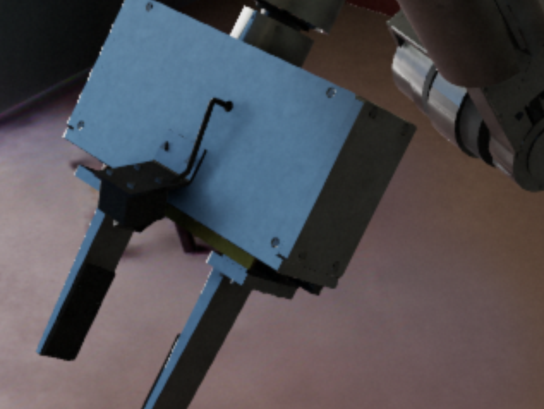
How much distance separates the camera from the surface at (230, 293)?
Depth: 55.4 cm.
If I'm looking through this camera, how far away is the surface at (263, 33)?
Depth: 55.7 cm.
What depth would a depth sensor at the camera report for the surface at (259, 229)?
Somewhere near 52.7 cm.
